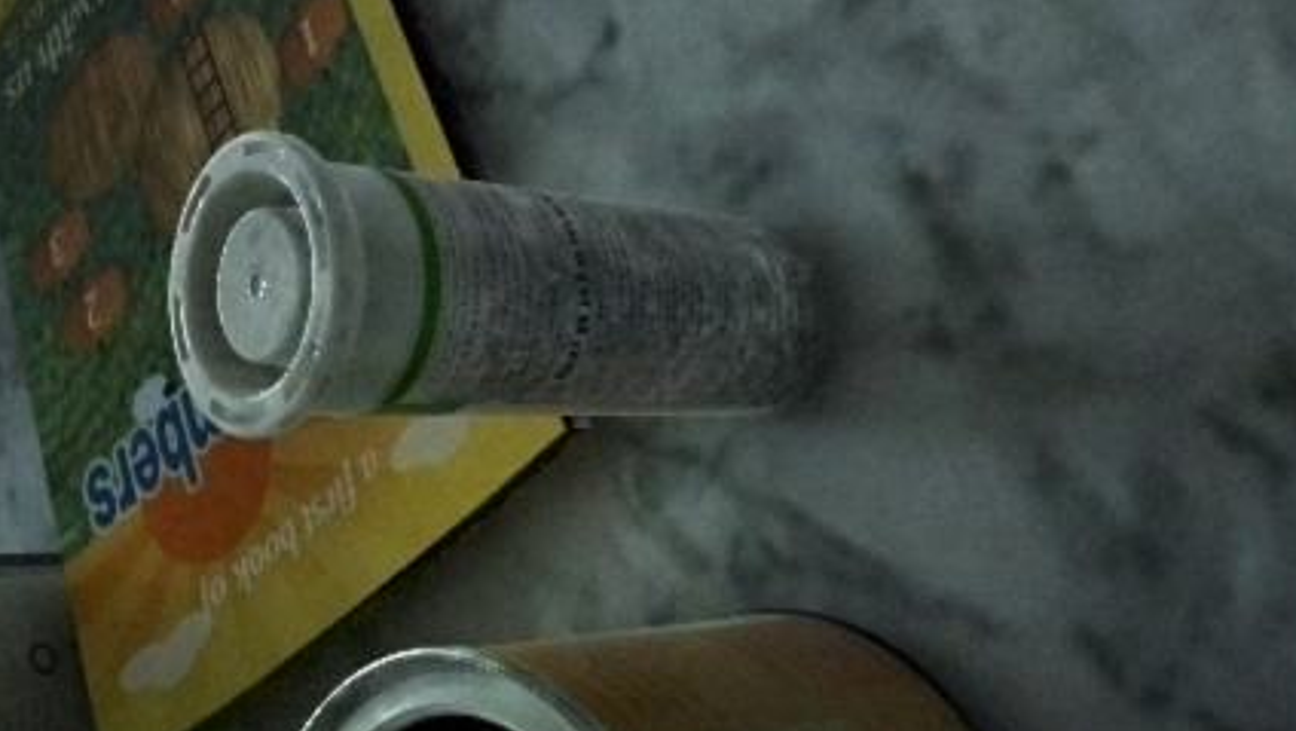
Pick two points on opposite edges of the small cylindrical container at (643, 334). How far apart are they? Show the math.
Physical size ~ 2.8 cm
Opposite edges: (565, 415), (581, 195)
Apparent size = sqrt((581 - 565)**2 + (415 - 195)**2) = 221 px
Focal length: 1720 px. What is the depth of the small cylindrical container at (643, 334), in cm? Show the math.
Distance = focal length * physical size / apparent size = 1720 * 2.8 / 221 = 21.8 cm
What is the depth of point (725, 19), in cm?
25.9
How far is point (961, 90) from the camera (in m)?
0.23
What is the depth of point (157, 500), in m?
0.34
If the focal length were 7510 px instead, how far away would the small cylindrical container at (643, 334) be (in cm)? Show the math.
Distance = focal length * physical size / apparent size = 7510 * 2.8 / 221 = 95.1 cm
